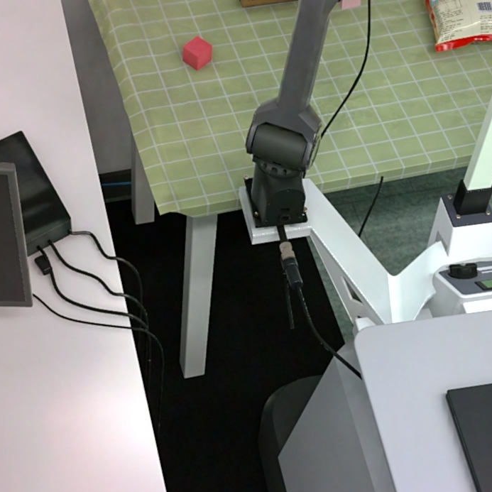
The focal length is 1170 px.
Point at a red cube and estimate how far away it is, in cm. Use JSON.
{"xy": [191, 55], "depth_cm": 197.4}
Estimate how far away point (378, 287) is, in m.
1.798
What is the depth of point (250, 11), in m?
2.093
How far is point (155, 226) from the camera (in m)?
2.689
